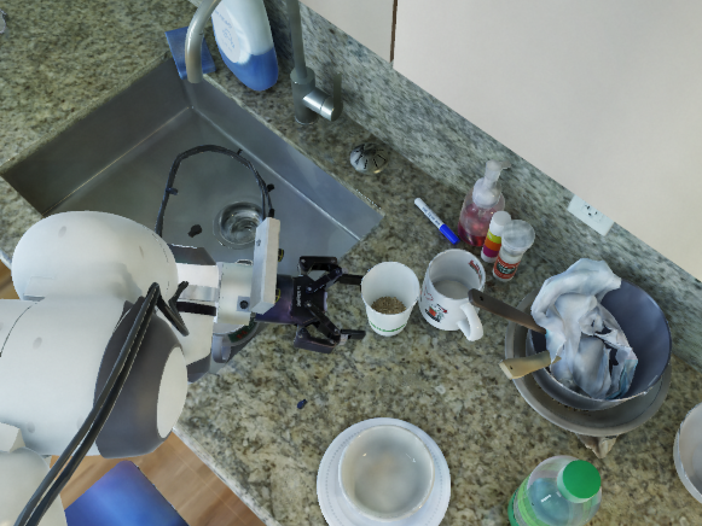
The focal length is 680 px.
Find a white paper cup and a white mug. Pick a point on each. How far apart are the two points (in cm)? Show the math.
White paper cup: at (378, 286), depth ≈ 106.1 cm
White mug: at (454, 276), depth ≈ 111.0 cm
Difference in the image plane ≈ 12.4 cm
Depth difference = 111.0 − 106.1 = 4.9 cm
Total distance = √(difference in the image plane² + depth difference²) = √(12.4² + 4.9²) = 13.3 cm
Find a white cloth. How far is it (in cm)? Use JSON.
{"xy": [563, 299], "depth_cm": 97.1}
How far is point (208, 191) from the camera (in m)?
1.392
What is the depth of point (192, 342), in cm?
85.1
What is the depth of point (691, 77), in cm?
37.2
